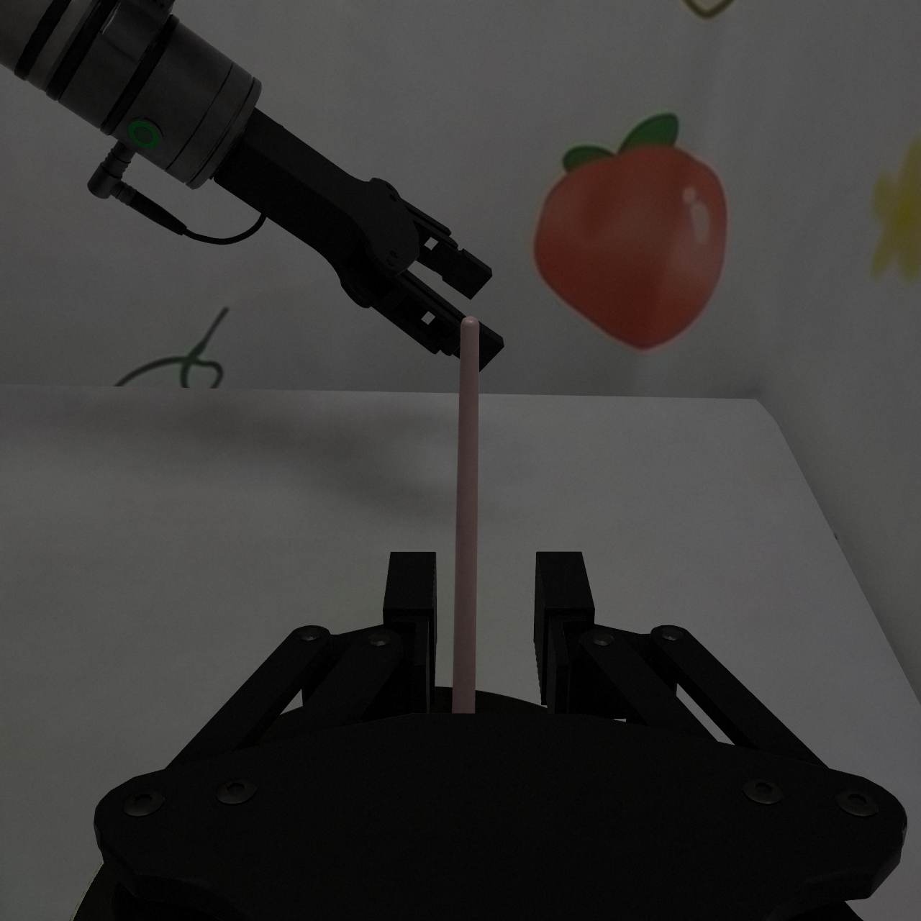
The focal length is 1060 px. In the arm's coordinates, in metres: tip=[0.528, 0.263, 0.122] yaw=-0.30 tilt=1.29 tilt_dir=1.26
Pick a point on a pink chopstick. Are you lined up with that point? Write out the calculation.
Pink chopstick: at (472, 324)
Spot straight below the gripper: (463, 830)
Error right in the image ≈ -0.003 m
Error up in the image ≈ 0.045 m
Image right, in the arm's axes = (cos(yaw), sin(yaw)) = (cos(-0.30), sin(-0.30)) = (0.955, -0.296)
Image up, in the arm's axes = (-sin(yaw), cos(yaw)) = (0.296, 0.955)
Move = error right * image right + error up * image up = -0.003 * (0.955, -0.296) + 0.045 * (0.296, 0.955) = (0.010, 0.044) m
New position = tip + move = (0.528, 0.263) + (0.010, 0.044) = (0.538, 0.307) m
Length of the move = sqrt(0.010^2 + 0.044^2) = 0.045 m
Lined up (within 0.02 m)? 0.045 >= 0.02, so no
